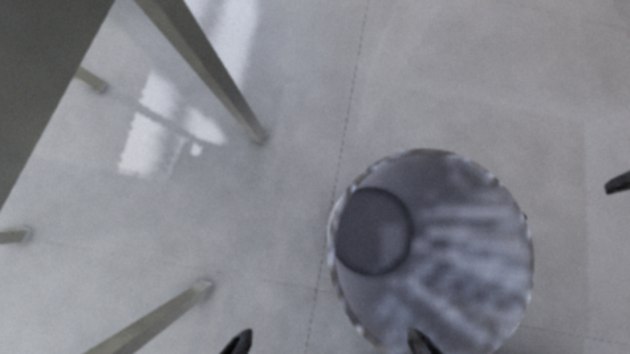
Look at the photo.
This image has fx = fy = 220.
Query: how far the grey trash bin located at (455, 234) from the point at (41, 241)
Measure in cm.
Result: The vector from the grey trash bin located at (455, 234) to the point at (41, 241) has a length of 77.6 cm.
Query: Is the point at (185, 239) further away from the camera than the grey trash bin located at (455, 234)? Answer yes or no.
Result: yes
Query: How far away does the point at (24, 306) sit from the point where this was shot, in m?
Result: In this image, the depth of the point at (24, 306) is roughly 0.436 m.
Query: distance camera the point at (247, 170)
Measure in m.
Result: Seen from the camera, the point at (247, 170) lies at a depth of 0.482 m.
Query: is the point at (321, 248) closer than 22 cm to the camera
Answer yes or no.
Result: no
